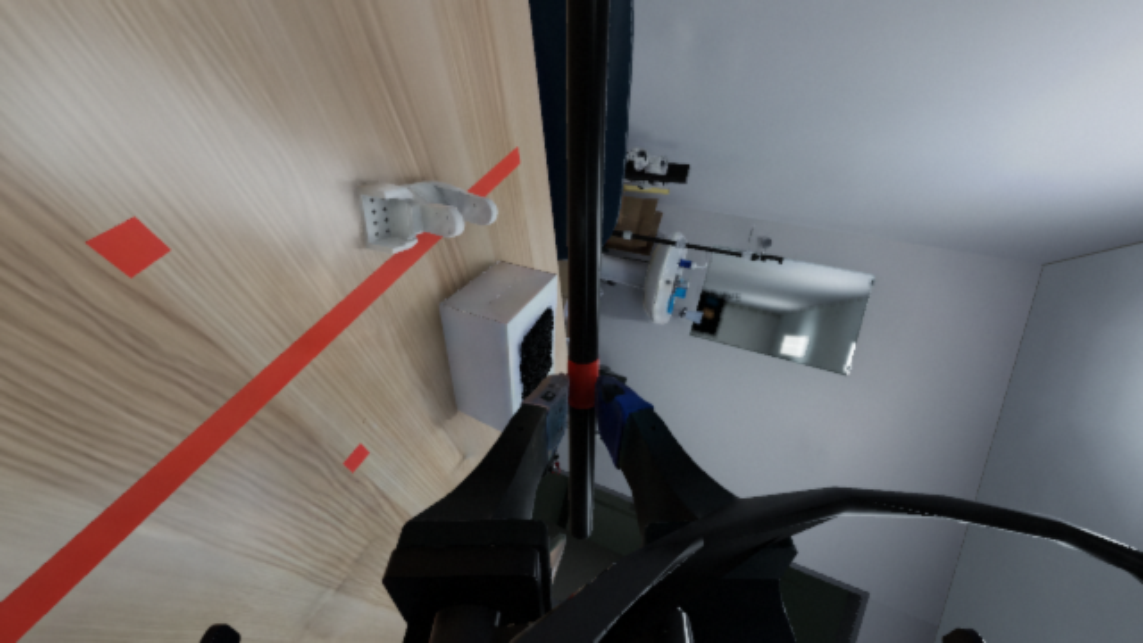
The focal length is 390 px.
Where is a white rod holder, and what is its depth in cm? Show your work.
Location: (440, 211)
Edges: (362, 221), (492, 200)
Span in the image = √((492 − 362)² + (221 − 200)²) = 132 px
Real span ≈ 9.8 cm
Depth = focal length × real span ÷ span in the image = 390 × 9.8 ÷ 132 = 29.0 cm
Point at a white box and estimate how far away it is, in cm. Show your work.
Location: (484, 392)
Edges: (456, 403), (525, 266)
Span in the image = √((525 − 456)² + (403 − 266)²) = 153 px
Real span ≈ 17.5 cm
Depth = focal length × real span ÷ span in the image = 390 × 17.5 ÷ 153 = 44.6 cm
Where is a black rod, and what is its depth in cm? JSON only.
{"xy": [581, 95], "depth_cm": 10.6}
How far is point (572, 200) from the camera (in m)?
0.120
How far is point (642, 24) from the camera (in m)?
1.132
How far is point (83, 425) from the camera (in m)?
0.173
